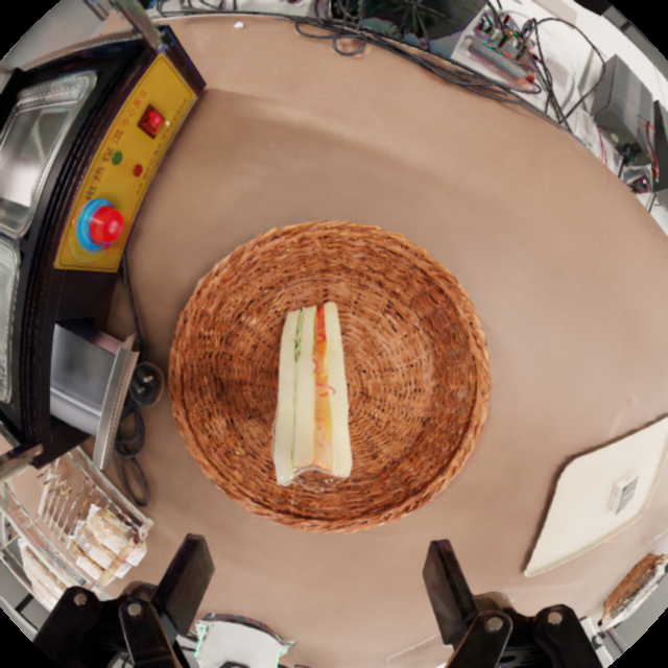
Prompt: Identify whichever of the black food machine @ (82,220) and the white tray @ (589,514) lies farther from the camera.
Options: the white tray | the black food machine
Response: the white tray

Prompt: Tell me the distance from the viewpoint to the brown basket @ (343,234).
Options: 22.5 centimeters | 7.8 centimeters | 38.2 centimeters | 13.2 centimeters
Response: 22.5 centimeters

Prompt: Estimate the camera's range to the sandwich @ (311,403).
Options: 20.3 centimeters | 11.8 centimeters
Response: 20.3 centimeters

Prompt: What distance separates the wire rack @ (117,564) from point (524,116)?
Options: 45.5 centimeters | 78.3 centimeters
Response: 78.3 centimeters

Prompt: camera to the wire rack @ (117,564) distance pls
Options: 3.5 centimeters | 6.5 centimeters | 22.4 centimeters | 12.1 centimeters
Response: 22.4 centimeters

Prompt: From this vantage point, how far off is point (232,26)?
Options: 24.6 centimeters | 39.1 centimeters
Response: 24.6 centimeters

Prompt: Say which is more distant from the camera: point (70,430) or point (58,312).
Options: point (58,312) | point (70,430)
Response: point (70,430)

Prompt: Tell me the distance between the camera and point (524,116).
Options: 25.9 centimeters | 51.0 centimeters
Response: 25.9 centimeters

